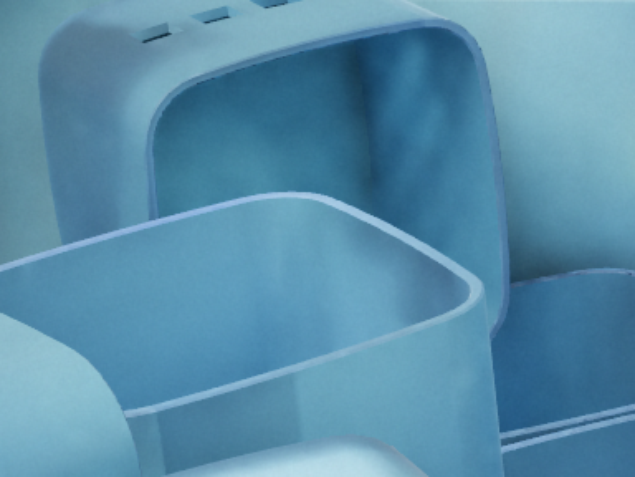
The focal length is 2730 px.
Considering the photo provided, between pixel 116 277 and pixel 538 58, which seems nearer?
pixel 116 277

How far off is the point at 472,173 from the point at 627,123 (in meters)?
0.05

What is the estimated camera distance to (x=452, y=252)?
0.58 metres

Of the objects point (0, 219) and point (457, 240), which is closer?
point (457, 240)

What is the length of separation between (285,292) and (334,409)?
0.08 metres

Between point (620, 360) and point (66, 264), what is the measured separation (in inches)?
7.19

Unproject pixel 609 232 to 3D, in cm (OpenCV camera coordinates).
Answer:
(6.5, -0.1, 60.7)

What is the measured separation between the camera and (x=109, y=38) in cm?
55.5

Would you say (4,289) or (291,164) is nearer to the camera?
(4,289)

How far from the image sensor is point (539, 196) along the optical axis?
0.61m

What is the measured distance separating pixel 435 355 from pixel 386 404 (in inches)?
0.43

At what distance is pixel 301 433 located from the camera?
0.41 m

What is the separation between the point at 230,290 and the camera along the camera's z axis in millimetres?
482

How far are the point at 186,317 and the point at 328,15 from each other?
0.09 meters

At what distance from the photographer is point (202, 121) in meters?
0.59

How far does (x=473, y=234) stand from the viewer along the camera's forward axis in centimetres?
57.0

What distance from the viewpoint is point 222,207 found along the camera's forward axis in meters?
0.48

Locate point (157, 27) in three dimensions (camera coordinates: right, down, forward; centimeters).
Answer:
(-3.2, -4.3, 55.6)

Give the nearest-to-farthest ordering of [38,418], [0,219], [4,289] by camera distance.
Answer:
[38,418]
[4,289]
[0,219]

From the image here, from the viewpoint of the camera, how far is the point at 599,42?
1.938ft

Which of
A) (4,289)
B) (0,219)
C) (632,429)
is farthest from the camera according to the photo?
(0,219)

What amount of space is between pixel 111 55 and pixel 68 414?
19.6 centimetres

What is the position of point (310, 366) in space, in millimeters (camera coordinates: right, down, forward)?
(-1, 19, 407)
